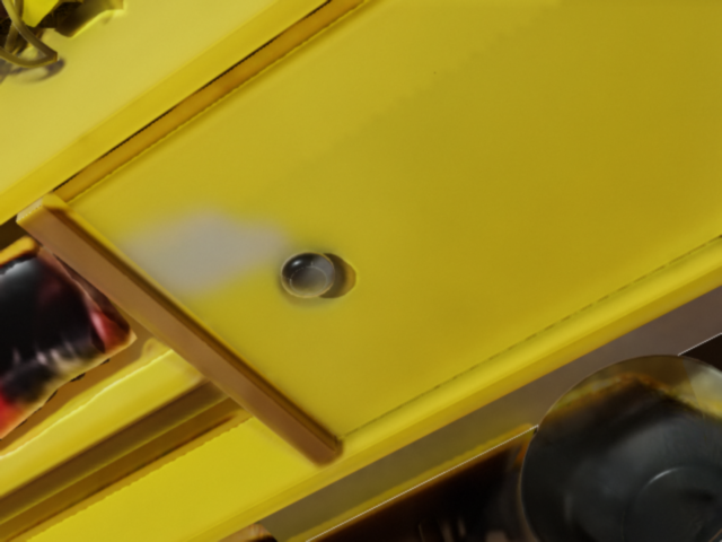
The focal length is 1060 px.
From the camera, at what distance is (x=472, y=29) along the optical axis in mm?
414

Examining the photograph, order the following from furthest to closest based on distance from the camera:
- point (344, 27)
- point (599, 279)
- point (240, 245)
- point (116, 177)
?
point (599, 279), point (240, 245), point (116, 177), point (344, 27)

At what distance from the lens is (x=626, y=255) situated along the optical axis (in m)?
0.501

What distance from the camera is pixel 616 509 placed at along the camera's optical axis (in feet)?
3.192

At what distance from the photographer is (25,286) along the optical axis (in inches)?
19.34

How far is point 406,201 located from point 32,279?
176 mm

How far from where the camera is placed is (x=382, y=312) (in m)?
0.508

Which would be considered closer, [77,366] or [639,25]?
[639,25]

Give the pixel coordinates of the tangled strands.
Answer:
(15, 10)

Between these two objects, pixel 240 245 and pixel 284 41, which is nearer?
pixel 284 41

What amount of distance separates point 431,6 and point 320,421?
23.9 centimetres

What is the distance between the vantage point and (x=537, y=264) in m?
0.499

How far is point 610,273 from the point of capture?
1.666 feet

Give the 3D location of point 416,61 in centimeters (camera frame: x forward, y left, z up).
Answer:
(42.0, -2.2, 8.3)

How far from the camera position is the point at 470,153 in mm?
452

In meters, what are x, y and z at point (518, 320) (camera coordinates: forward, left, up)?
(0.522, -0.077, -0.024)

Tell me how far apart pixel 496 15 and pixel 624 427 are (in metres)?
0.642

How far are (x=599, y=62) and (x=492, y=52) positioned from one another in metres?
0.045
